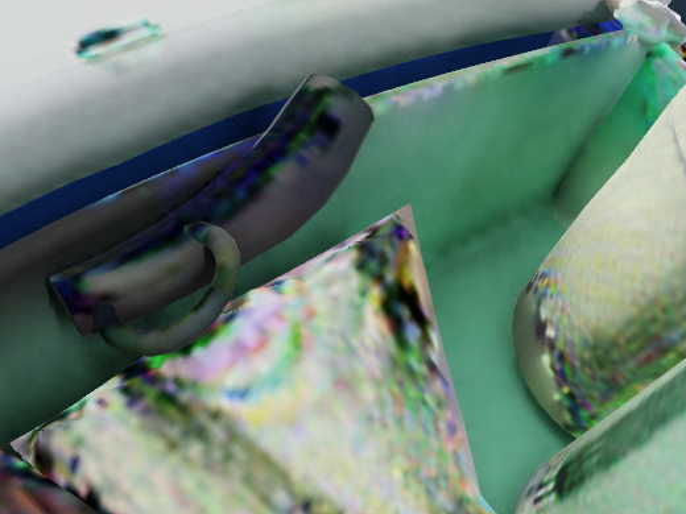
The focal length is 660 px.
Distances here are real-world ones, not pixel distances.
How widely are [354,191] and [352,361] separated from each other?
8.9 cm

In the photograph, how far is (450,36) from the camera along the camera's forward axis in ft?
0.92

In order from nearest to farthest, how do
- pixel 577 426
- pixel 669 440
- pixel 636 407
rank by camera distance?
pixel 669 440
pixel 636 407
pixel 577 426

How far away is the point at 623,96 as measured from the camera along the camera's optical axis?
32.6 cm

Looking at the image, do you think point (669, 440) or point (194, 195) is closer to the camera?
point (669, 440)

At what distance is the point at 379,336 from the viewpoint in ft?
0.66

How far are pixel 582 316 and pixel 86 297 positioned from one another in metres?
0.18

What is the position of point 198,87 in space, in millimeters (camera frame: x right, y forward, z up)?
(-49, 215, 57)

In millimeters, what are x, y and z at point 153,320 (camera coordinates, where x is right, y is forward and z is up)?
(-69, 235, -21)

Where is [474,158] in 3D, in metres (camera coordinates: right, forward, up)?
(0.058, 0.295, 0.045)

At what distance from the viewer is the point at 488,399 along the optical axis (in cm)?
30.1

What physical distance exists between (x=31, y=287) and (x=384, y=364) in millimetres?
110

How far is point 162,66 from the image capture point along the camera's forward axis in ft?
0.64

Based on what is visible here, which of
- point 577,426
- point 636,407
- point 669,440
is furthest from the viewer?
point 577,426

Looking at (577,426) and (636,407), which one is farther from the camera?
(577,426)

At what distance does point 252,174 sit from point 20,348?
9.3cm

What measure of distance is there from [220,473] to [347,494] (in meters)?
0.04

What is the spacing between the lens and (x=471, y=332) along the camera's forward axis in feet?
1.05

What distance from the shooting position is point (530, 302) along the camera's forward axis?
0.30 metres

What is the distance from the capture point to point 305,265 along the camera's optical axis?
209 mm

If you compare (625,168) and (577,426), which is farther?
(577,426)

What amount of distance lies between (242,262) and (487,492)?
0.16 meters

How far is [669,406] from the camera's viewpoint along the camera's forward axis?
17.0 centimetres
